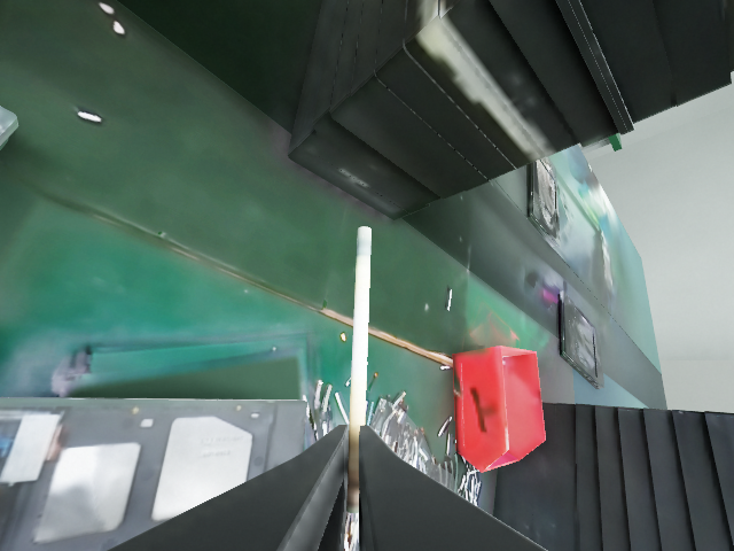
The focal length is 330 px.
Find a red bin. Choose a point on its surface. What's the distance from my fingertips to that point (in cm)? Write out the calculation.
Where the fingertips would meet: pixel (354, 445), depth ≈ 9.5 cm
Red bin: pixel (490, 386), depth ≈ 37.9 cm
Forward = object depth − fingertip depth = 37.9 − 9.5 = 28.4 cm
Right of the fingertips ≈ 14.7 cm
Down from the fingertips ≈ 7.9 cm
Distance = √(forward² + right² + down²) = √(28.4² + 14.7² + 7.9²) = 32.9 cm
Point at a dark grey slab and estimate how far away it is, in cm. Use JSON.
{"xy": [643, 520], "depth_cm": 32.3}
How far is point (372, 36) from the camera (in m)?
0.239
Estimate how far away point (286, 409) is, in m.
0.192
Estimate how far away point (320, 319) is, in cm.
30.3
